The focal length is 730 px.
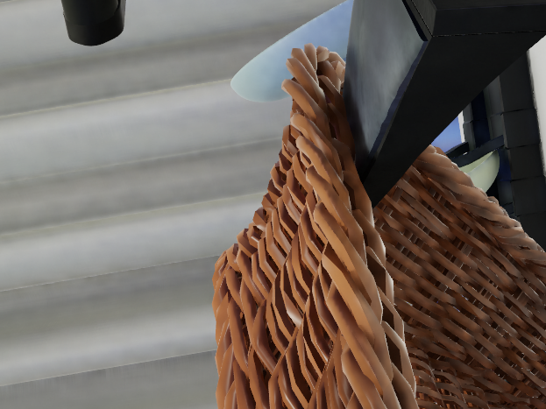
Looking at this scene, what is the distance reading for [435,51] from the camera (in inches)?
4.92

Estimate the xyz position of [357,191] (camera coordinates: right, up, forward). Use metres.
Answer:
(0.017, 0.003, 0.150)

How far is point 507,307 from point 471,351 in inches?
0.86

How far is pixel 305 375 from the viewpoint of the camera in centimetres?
15.2

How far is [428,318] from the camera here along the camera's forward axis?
10.11 inches

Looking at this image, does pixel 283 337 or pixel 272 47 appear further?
pixel 272 47

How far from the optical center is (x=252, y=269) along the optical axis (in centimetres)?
19.4

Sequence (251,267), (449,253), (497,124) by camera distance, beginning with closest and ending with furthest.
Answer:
(251,267) < (449,253) < (497,124)

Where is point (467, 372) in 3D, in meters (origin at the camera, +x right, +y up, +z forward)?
(0.074, -0.064, 0.278)

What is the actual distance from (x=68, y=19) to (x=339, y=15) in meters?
0.358

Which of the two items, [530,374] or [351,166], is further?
[530,374]

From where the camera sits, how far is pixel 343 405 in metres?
0.132

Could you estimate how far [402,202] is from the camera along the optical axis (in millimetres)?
237

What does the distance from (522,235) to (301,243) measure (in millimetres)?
128

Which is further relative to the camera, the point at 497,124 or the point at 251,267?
the point at 497,124

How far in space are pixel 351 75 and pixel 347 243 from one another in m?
0.049

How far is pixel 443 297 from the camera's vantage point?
10.03 inches

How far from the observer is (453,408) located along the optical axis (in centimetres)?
26.1

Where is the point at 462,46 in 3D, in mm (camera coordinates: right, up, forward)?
(32, 27, 124)

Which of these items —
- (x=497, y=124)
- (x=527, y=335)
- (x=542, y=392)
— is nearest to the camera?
(x=527, y=335)

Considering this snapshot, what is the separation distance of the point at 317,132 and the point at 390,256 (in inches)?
3.72

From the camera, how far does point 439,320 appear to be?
26.4cm
